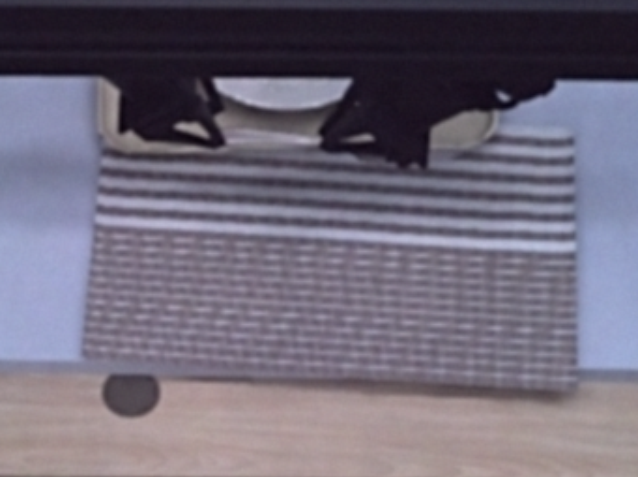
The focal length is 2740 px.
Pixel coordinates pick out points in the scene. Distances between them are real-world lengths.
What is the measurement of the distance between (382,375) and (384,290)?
91mm

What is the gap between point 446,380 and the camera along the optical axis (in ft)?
8.086

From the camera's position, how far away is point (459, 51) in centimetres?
98.2

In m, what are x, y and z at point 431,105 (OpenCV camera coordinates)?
(0.097, -0.115, 2.382)

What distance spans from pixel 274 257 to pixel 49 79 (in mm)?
299

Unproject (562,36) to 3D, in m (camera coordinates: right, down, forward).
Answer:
(0.087, -0.073, 0.990)

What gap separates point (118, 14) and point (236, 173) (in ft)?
5.352

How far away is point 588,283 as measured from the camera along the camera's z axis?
8.328 ft

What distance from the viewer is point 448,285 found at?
2.525m

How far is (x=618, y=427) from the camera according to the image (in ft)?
8.126

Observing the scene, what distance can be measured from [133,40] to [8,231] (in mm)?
1571

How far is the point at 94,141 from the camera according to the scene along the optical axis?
2600mm

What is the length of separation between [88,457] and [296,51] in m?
1.483

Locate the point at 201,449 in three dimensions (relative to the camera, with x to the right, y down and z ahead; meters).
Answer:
(-0.105, 0.188, 2.436)

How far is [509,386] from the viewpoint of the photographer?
97.06 inches

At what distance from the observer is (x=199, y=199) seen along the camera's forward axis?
8.415 ft

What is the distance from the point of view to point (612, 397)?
2495 mm
